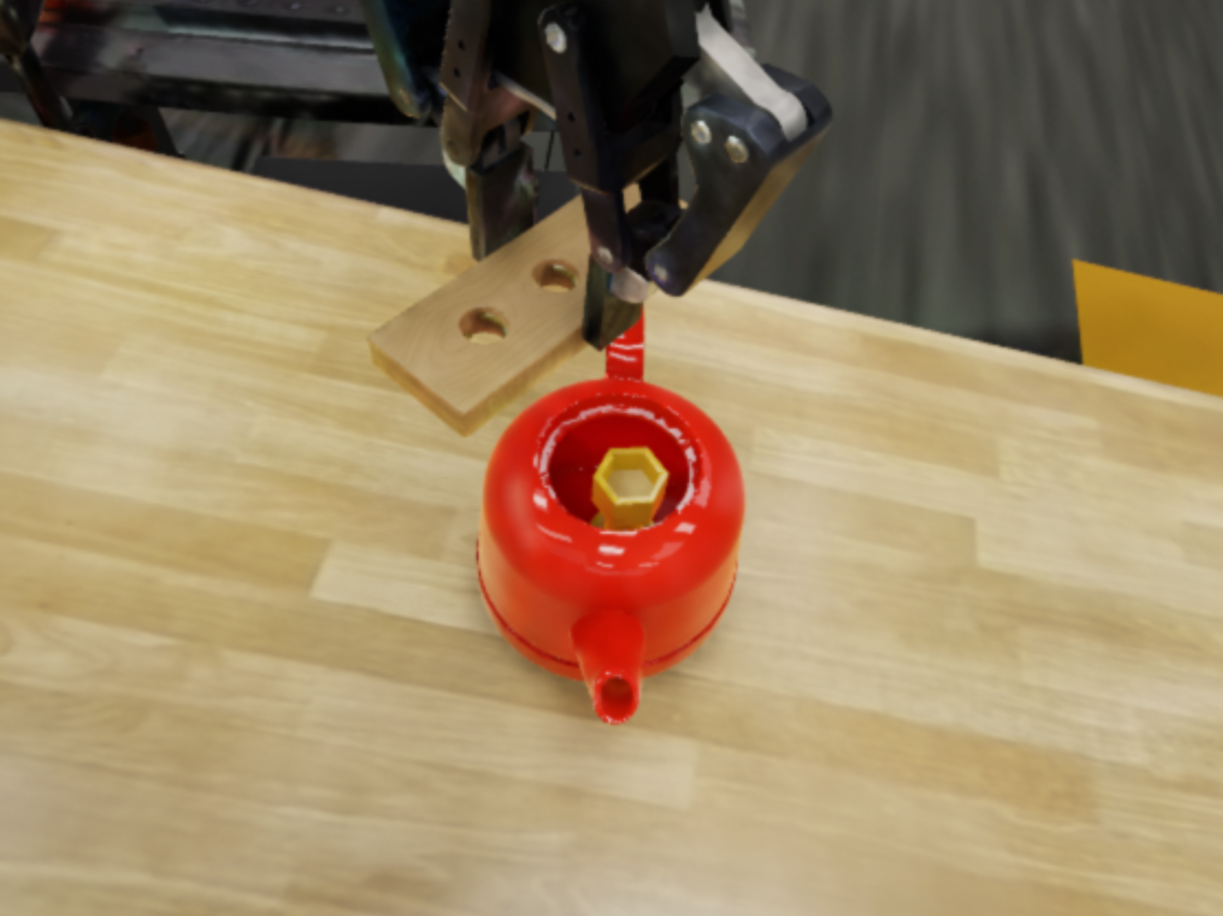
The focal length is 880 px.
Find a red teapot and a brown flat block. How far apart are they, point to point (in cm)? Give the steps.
Red teapot: pixel (585, 631), depth ≈ 29.7 cm
Brown flat block: pixel (550, 251), depth ≈ 28.1 cm
Difference across the image ≈ 12.5 cm
Depth difference = 29.7 - 28.1 = 1.6 cm
Straight-line distance = sqrt(difference across the image^2 + depth difference^2) = sqrt(12.5^2 + 1.6^2) = 12.6 cm
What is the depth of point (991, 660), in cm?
39.1
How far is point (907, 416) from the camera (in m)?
0.46
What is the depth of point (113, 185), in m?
0.46
